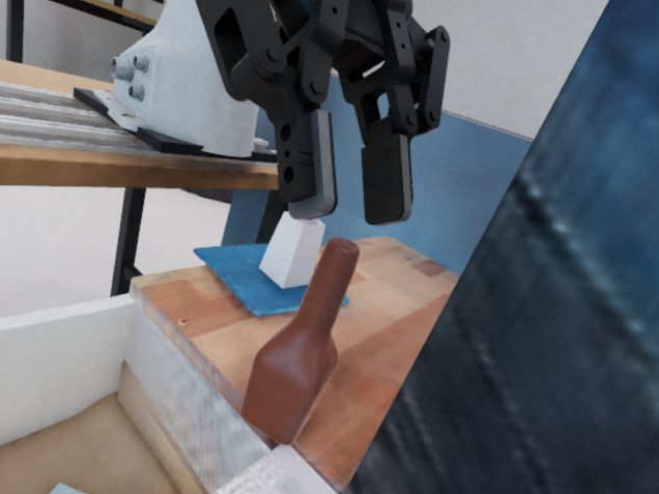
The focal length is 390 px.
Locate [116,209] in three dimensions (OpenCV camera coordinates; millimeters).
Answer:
(-866, -151, 1563)

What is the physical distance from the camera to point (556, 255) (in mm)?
120

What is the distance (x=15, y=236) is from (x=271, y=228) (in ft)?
3.299

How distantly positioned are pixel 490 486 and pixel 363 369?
0.445ft

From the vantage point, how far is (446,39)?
206mm

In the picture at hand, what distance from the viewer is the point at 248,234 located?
2.527 feet

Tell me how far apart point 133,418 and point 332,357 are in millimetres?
183

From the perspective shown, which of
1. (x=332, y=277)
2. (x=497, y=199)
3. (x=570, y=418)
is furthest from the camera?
(x=497, y=199)

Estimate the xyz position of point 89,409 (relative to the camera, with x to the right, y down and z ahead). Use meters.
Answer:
(-0.177, 0.120, 0.277)

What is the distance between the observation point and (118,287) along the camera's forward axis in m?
0.997

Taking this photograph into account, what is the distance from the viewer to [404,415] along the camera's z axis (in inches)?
6.05

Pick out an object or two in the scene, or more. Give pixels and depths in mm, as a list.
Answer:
- brown bottle (271, 391): 180 mm
- blue cloth (255, 284): 313 mm
- white container (296, 240): 312 mm

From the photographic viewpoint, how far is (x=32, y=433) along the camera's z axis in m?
0.251

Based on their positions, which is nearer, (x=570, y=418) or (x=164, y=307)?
(x=570, y=418)

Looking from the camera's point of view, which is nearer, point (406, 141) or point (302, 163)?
point (302, 163)

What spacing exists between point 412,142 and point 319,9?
0.411 m

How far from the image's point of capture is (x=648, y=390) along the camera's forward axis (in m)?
0.111

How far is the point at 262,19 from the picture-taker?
13.2cm
